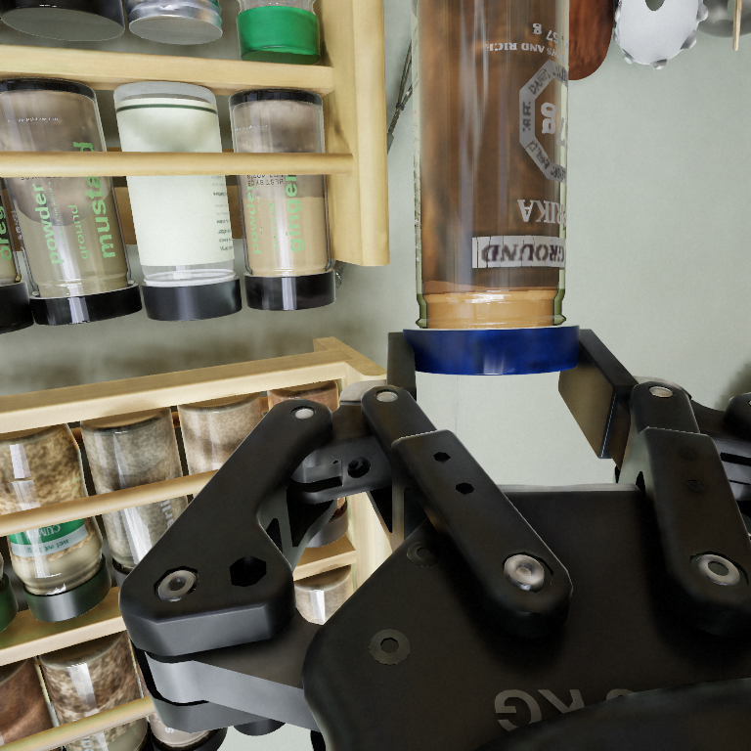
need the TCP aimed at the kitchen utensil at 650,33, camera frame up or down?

up

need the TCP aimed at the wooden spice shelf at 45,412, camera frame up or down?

down

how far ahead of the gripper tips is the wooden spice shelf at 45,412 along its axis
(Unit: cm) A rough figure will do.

about 8 cm

